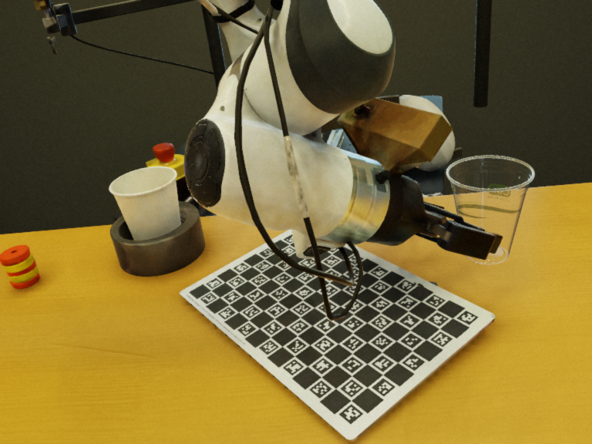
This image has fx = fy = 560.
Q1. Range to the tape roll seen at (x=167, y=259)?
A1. 719 mm

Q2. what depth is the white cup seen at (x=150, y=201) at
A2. 708 mm

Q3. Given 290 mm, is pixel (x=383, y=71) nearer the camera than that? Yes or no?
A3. no

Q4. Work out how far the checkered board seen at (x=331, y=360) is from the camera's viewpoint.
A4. 533 mm

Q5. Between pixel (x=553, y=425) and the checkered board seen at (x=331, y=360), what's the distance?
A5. 195 mm

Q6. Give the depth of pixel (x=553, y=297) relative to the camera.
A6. 592 mm

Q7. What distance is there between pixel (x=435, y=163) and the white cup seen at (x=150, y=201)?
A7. 498 mm

